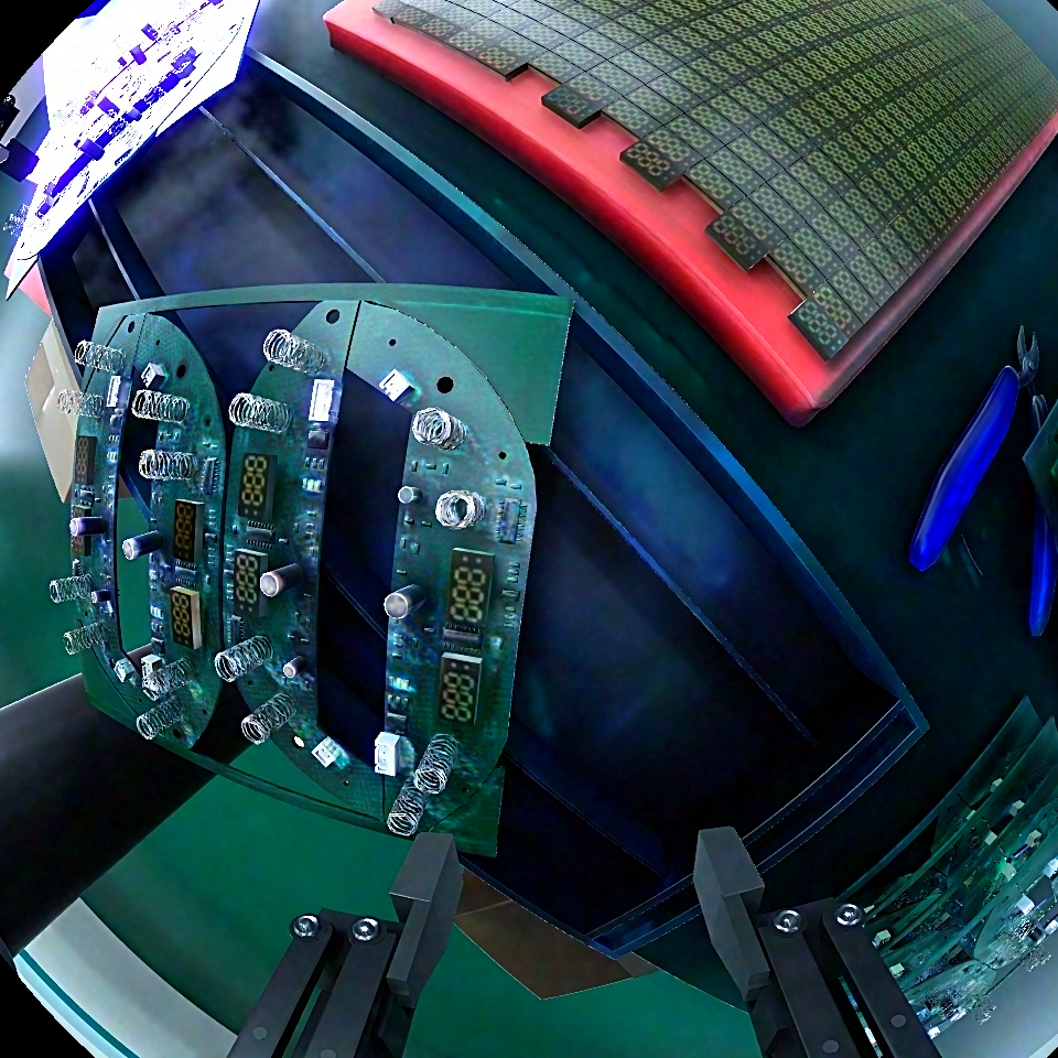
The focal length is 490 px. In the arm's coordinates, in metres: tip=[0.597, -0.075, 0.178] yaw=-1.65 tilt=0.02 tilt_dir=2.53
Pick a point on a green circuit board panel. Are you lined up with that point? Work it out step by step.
Green circuit board panel: at (468, 498)
Going straight down, the gripper lands at: (577, 698)
Error right in the image ~ -0.024 m
Error up in the image ~ 0.072 m
Image right, in the arm's axes = (cos(yaw), sin(yaw)) = (cos(-1.65), sin(-1.65)) = (-0.079, -0.997)
Image up, in the arm's axes = (-sin(yaw), cos(yaw)) = (0.997, -0.079)
Move = error right * image right + error up * image up = -0.024 * (-0.079, -0.997) + 0.072 * (0.997, -0.079) = (0.074, 0.018) m
New position = tip + move = (0.597, -0.075) + (0.074, 0.018) = (0.671, -0.057) m
Length of the move = sqrt(0.074**2 + 0.018**2) = 0.076 m
Lined up (within 0.02 m)? 0.076 >= 0.02, so no
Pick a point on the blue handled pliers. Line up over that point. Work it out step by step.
Blue handled pliers: at (968, 470)
Going straight down, the gripper lands at: (577, 698)
Error right in the image ~ 0.155 m
Error up in the image ~ 0.085 m
Image right, in the arm's axes = (cos(yaw), sin(yaw)) = (cos(-1.65), sin(-1.65)) = (-0.079, -0.997)
Image up, in the arm's axes = (-sin(yaw), cos(yaw)) = (0.997, -0.079)
Move = error right * image right + error up * image up = 0.155 * (-0.079, -0.997) + 0.085 * (0.997, -0.079) = (0.072, -0.161) m
New position = tip + move = (0.597, -0.075) + (0.072, -0.161) = (0.669, -0.236) m
Length of the move = sqrt(0.072**2 + (-0.161)**2) = 0.176 m
Lined up already (within 0.02 m)? 0.176 >= 0.02, so no
